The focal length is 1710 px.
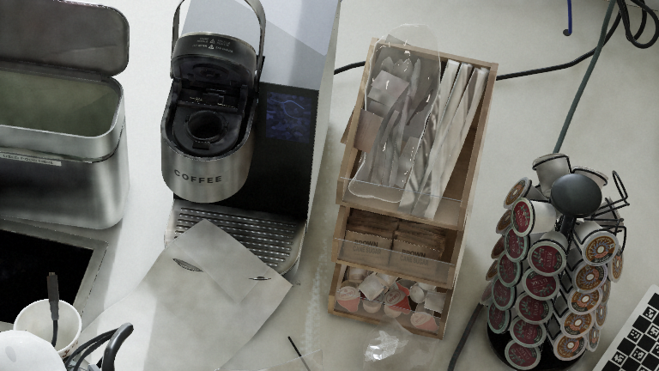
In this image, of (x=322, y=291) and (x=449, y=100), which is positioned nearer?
(x=449, y=100)

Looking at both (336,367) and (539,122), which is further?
(539,122)

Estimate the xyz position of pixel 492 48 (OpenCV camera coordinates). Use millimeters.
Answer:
(265, -222, 2775)

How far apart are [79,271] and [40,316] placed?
0.422 m

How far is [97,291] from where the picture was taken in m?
2.457

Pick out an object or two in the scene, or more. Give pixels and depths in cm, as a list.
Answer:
- coffee maker (246, 53): 223.2 cm
- wrapped utensil (460, 118): 221.4 cm
- coffee pod carousel (584, 191): 217.8 cm

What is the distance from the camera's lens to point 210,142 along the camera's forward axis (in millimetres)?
2264

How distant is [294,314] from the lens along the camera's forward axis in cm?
244.9

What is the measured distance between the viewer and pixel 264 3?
7.775 feet

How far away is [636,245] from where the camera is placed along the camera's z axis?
255.3 cm

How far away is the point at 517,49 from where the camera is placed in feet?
9.109

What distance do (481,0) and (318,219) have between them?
0.530 m

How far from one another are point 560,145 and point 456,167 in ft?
1.343

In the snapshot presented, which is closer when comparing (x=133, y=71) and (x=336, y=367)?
(x=336, y=367)

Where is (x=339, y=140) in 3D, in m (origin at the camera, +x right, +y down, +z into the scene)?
(0.015, -0.070, 2.645)

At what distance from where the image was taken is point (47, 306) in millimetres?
2278

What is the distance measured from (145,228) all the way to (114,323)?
6.82 inches

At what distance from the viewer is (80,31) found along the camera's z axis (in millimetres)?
2378
